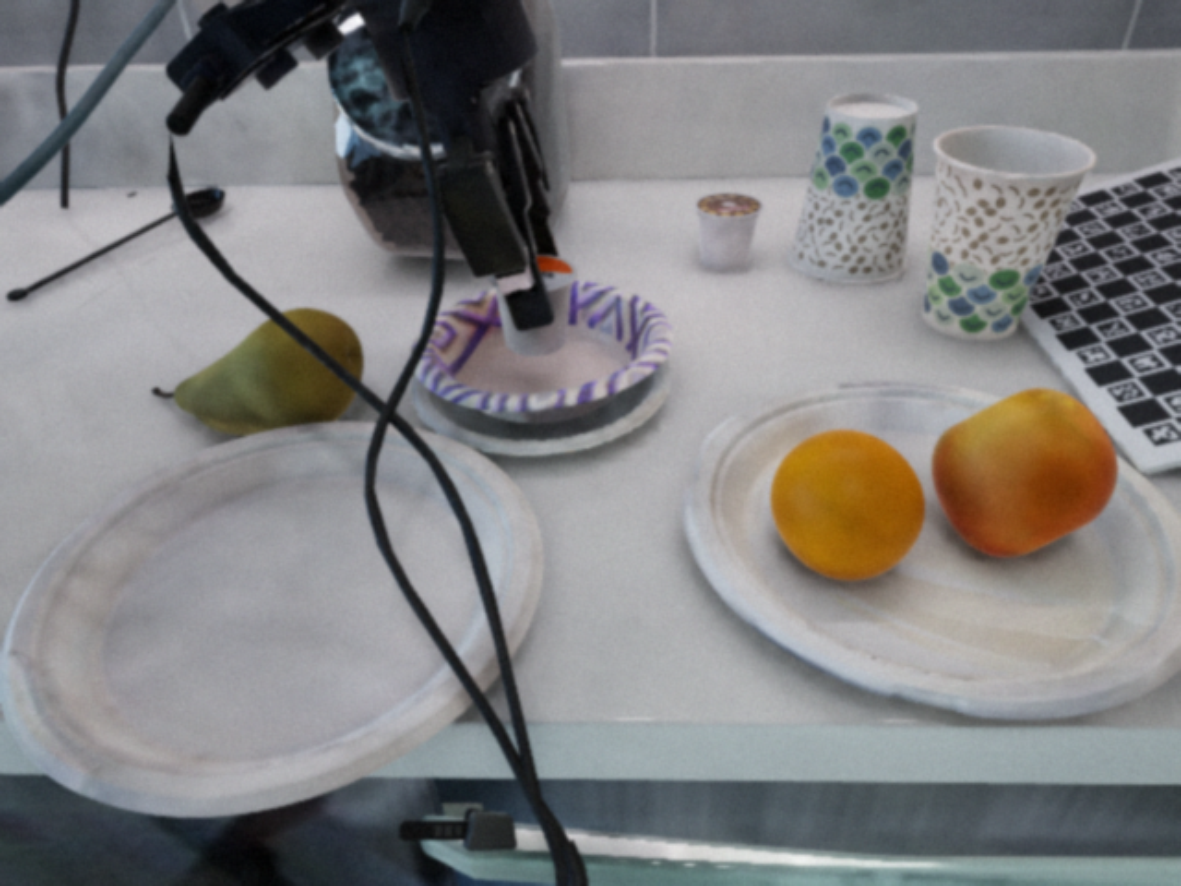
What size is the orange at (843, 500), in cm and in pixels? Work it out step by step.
True span ≈ 6.6 cm
Edge pixels: (791, 448), (902, 559)
Span in the image = √((902 − 791)² + (559 − 448)²) = 157 px
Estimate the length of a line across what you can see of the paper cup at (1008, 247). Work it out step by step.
True span ≈ 13.0 cm
Edge pixels: (1003, 337), (1015, 127)
Span in the image = √((1015 − 1003)² + (337 − 127)²) = 210 px
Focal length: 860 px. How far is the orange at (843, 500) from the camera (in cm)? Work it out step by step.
Depth = focal length × true span ÷ span in the image = 860 × 6.6 ÷ 157 = 36.2 cm
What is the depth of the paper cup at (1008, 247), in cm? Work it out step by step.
Depth = focal length × true span ÷ span in the image = 860 × 13.0 ÷ 210 = 53.2 cm
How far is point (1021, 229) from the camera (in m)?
0.50
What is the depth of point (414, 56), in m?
0.38
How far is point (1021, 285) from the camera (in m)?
0.53
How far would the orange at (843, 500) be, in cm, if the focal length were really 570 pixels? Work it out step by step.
Depth = focal length × true span ÷ span in the image = 570 × 6.6 ÷ 157 = 24.0 cm
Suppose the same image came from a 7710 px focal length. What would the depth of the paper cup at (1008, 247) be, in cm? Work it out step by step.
Depth = focal length × true span ÷ span in the image = 7710 × 13.0 ÷ 210 = 477.3 cm
